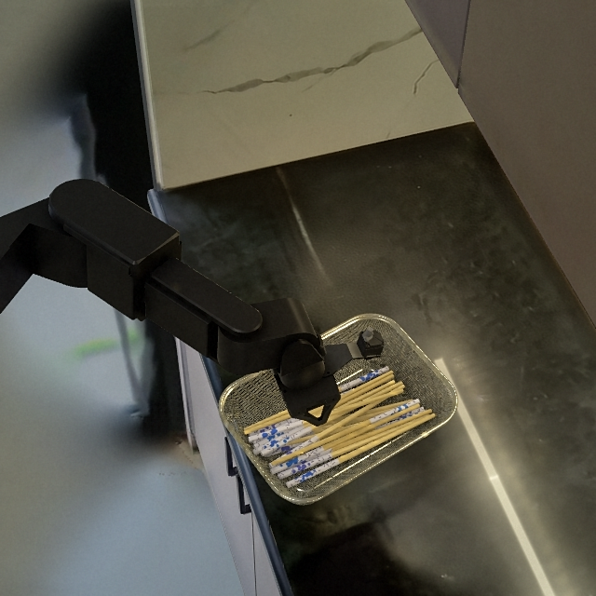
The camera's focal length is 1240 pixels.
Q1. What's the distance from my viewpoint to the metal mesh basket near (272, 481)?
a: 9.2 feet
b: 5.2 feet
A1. b

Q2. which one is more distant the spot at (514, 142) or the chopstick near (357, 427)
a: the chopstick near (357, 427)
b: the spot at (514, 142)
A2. a

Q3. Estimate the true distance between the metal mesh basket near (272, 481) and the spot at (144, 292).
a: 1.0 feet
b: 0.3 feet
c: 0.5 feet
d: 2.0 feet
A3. a

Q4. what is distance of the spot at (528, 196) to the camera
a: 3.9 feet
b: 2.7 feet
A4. a

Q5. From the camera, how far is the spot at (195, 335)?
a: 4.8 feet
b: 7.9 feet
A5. a

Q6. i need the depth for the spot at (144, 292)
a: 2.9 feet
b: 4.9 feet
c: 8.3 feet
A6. b

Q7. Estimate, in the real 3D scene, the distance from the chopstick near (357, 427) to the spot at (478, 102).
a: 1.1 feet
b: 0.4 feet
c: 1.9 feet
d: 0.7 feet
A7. c

